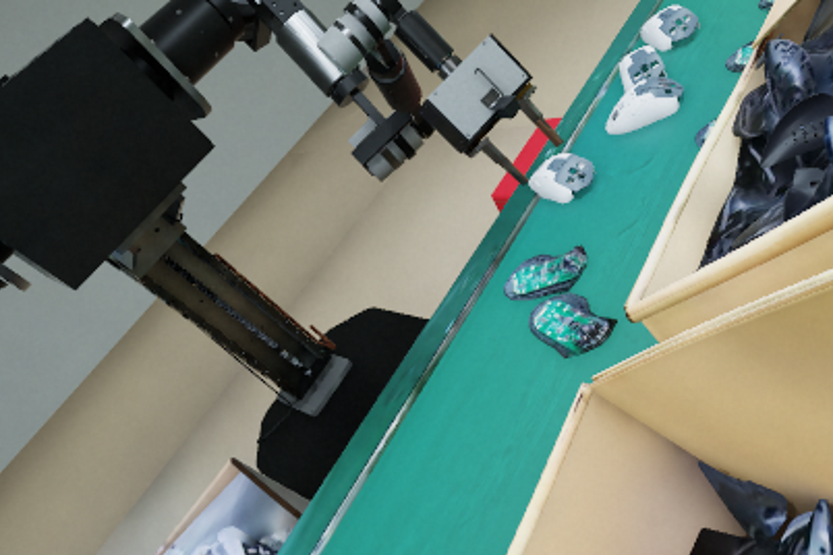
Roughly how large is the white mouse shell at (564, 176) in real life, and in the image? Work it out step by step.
True span ~ 8.0 cm
Edge pixels: (543, 198), (584, 157)
Span in the image = sqrt((584 - 543)**2 + (198 - 157)**2) = 58 px
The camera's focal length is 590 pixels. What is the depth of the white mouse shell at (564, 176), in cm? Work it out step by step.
Distance from the camera = focal length * true span / span in the image = 590 * 8.0 / 58 = 81.4 cm
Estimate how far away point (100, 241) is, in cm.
93.1
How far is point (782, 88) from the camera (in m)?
0.514
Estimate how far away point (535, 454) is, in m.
0.596
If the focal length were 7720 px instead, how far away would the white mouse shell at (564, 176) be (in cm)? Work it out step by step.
Distance from the camera = focal length * true span / span in the image = 7720 * 8.0 / 58 = 1064.8 cm
